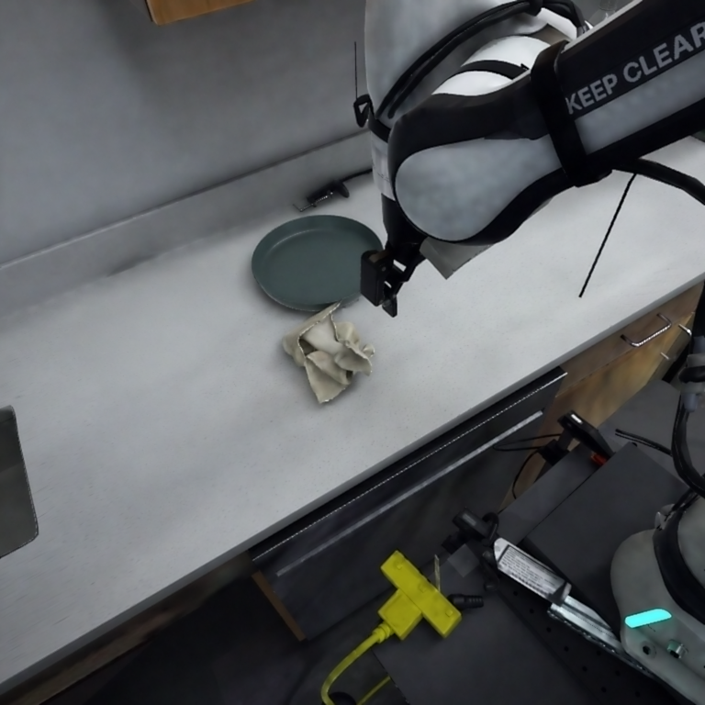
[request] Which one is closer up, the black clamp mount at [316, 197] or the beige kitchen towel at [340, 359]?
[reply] The beige kitchen towel
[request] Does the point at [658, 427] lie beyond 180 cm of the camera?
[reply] No
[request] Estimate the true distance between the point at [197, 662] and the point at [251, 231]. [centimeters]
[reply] About 111.9 cm
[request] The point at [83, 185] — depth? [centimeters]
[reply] About 89.9 cm
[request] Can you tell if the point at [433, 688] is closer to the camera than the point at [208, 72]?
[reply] Yes
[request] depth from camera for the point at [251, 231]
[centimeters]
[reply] About 108.8 cm
